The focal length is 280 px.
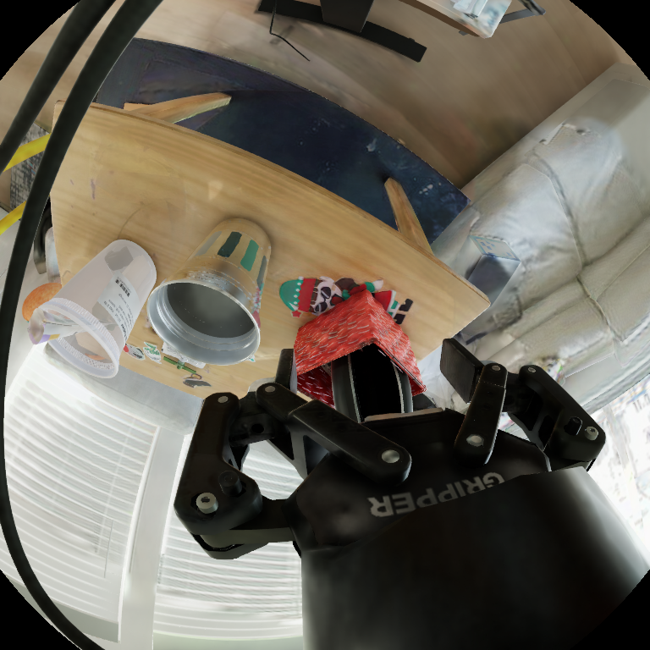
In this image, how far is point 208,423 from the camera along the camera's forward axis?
0.283ft

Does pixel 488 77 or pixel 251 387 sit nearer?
pixel 251 387

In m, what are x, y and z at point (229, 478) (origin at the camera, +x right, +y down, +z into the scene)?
(-0.023, 0.038, 0.059)

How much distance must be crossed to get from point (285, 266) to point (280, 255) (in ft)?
0.051

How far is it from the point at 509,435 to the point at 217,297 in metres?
0.277

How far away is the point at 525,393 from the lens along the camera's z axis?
0.104m

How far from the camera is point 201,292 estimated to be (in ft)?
0.877

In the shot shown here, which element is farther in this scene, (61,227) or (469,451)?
(61,227)

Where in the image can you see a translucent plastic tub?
(111, 312)

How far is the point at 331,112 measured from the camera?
1.888ft

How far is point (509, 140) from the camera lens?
0.840m

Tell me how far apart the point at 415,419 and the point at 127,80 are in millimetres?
1015

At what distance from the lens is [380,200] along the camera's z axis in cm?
75.8

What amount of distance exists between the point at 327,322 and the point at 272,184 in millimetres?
169

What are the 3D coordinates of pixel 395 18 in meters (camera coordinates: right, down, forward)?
(0.256, -1.111, 0.547)

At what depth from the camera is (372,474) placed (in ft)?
0.210

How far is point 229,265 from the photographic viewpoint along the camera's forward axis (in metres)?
0.202
